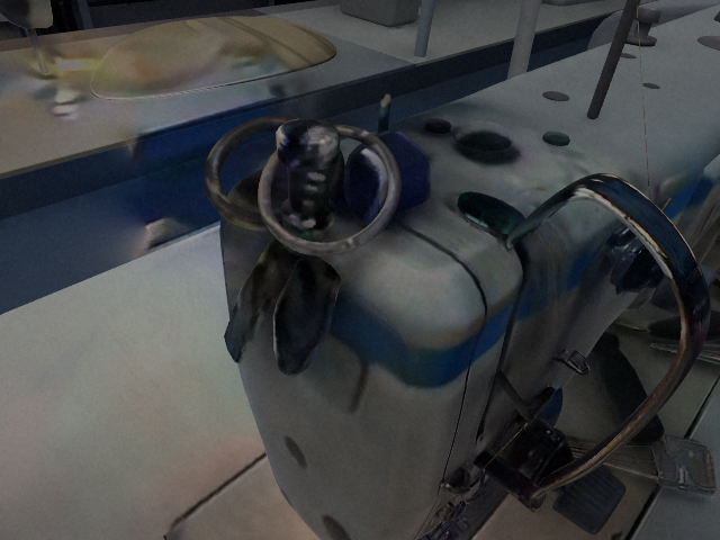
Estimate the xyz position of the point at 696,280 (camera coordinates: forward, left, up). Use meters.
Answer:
(0.091, -0.061, -0.002)

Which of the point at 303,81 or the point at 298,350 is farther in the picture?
the point at 303,81

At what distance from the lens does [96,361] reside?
35.2 cm

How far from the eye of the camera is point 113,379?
34.1cm

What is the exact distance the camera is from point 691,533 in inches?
11.11

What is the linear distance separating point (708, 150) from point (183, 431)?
0.998 feet

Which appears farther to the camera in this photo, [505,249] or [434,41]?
[434,41]

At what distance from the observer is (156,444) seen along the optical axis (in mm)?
305

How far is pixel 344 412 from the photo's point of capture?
135 millimetres

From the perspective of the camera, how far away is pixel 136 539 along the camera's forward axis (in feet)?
0.86

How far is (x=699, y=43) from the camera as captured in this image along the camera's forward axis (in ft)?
0.89

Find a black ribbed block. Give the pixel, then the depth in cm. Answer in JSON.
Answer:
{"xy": [594, 509], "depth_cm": 15.9}

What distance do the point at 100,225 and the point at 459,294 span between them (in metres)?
0.57

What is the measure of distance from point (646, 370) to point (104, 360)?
39.6 centimetres

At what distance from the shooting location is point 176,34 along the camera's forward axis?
842 millimetres

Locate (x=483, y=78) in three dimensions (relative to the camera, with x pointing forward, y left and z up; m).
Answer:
(1.079, -0.265, 0.413)

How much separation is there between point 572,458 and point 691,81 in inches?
6.55

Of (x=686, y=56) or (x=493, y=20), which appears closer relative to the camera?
(x=686, y=56)
